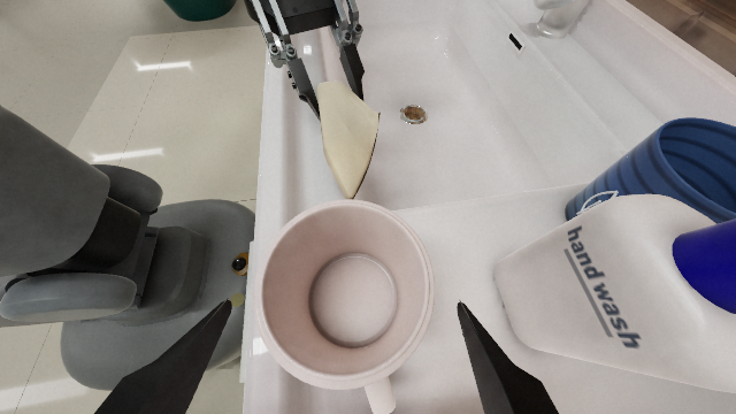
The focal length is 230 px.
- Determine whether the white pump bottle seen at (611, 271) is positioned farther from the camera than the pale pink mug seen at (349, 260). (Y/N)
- N
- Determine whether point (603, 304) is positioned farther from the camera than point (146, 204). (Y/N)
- N
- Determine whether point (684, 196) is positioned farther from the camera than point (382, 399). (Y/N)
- Y
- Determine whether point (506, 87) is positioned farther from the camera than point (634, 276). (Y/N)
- Y
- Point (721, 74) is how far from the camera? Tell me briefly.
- The camera is 23.7 cm from point (721, 74).
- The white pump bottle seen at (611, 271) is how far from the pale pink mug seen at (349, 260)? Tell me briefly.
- Roughly 15.5 cm in a straight line.
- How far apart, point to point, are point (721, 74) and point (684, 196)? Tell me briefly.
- Somewhere around 25.1 cm.
